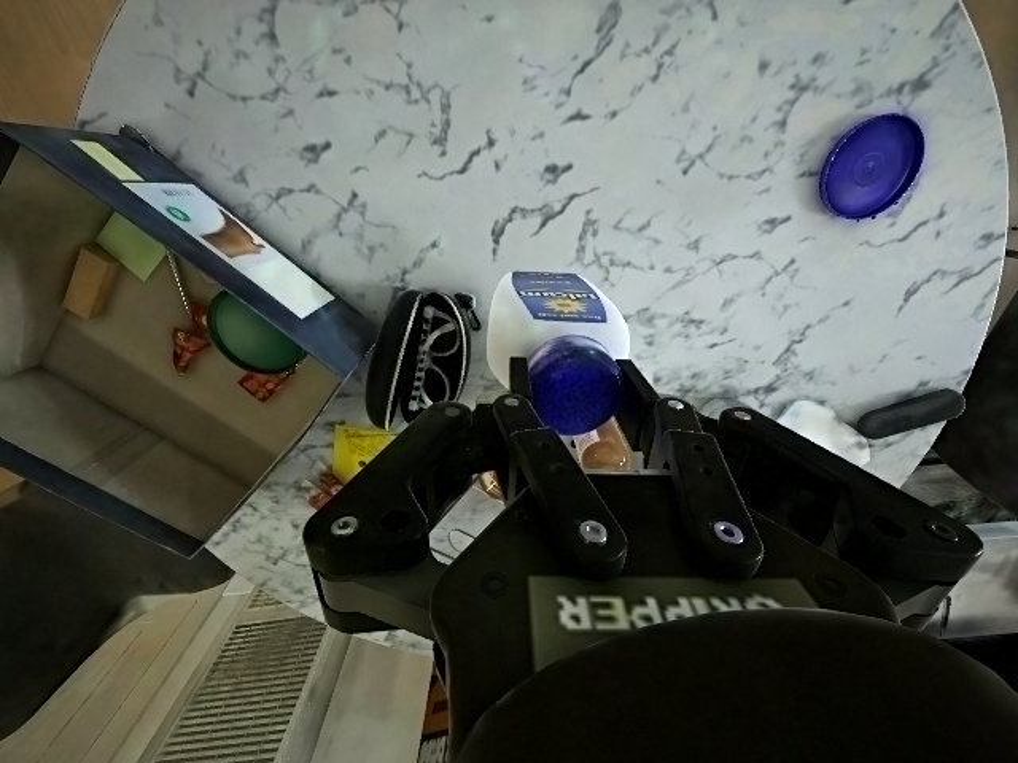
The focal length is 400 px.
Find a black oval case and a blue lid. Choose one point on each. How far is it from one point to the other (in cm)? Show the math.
Black oval case: at (387, 353), depth ≈ 36.4 cm
Blue lid: at (858, 182), depth ≈ 37.5 cm
Offset in the image plane ≈ 47.1 cm
Depth offset = 37.5 − 36.4 = 1.1 cm
Distance = √(offset in the image plane² + depth offset²) = √(47.1² + 1.1²) = 47.1 cm
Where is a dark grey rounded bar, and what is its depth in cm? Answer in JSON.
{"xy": [923, 409], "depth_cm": 46.9}
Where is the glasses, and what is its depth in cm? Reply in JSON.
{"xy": [428, 390], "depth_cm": 45.6}
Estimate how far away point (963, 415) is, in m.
0.79
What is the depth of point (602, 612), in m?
0.07
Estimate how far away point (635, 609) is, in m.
0.07
